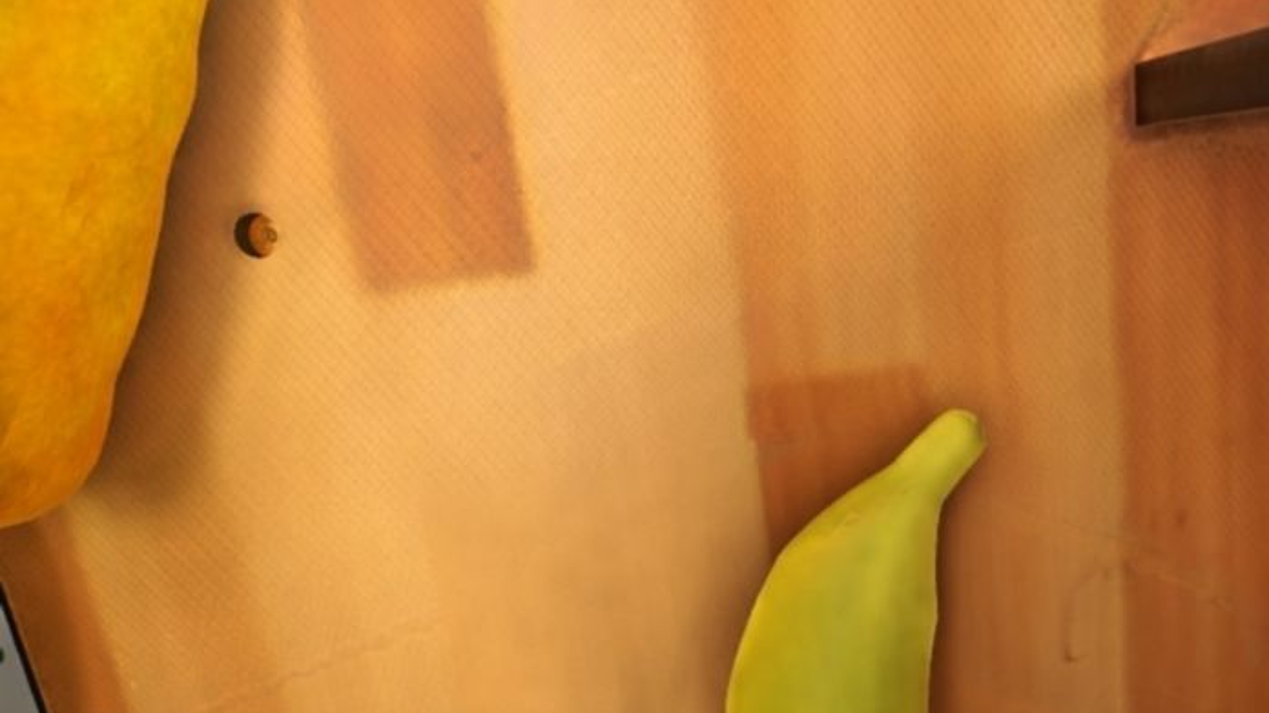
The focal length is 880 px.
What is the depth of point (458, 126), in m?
0.138
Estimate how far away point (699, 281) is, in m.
0.142
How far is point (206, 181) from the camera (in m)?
0.141
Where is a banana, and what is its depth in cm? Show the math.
Position in the image: (843, 617)
Edge pixels: (736, 657), (929, 674)
Size in the image = sqrt((929 - 736)^2 + (674 - 657)^2) = 194 px
Real size ≈ 3.0 cm
Distance = focal length * real size / size in the image = 880 * 3.0 / 194 = 13.6 cm
